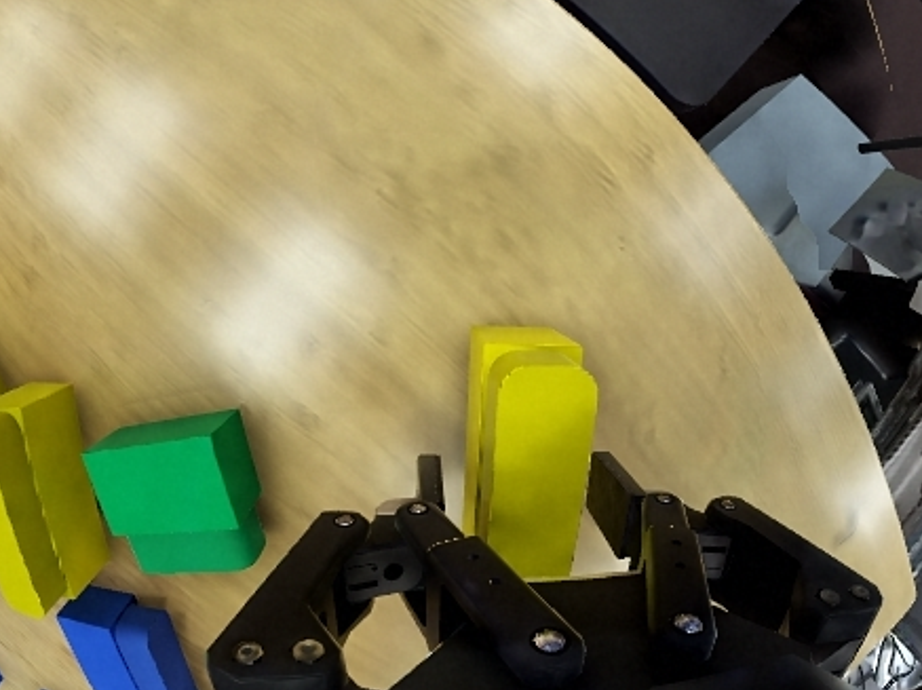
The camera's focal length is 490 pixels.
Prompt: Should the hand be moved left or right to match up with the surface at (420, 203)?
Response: left

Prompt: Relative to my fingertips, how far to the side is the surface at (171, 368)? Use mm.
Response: left by 137 mm

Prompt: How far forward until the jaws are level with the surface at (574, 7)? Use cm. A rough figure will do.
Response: ~8 cm

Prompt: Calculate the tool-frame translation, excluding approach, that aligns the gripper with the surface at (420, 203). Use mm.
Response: left by 34 mm, up by 96 mm

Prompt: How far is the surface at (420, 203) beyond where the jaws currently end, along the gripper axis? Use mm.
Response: ~24 mm

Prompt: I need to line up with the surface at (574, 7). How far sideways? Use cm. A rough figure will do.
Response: right by 5 cm

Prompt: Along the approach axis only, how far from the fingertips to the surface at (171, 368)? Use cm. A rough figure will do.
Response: ~2 cm

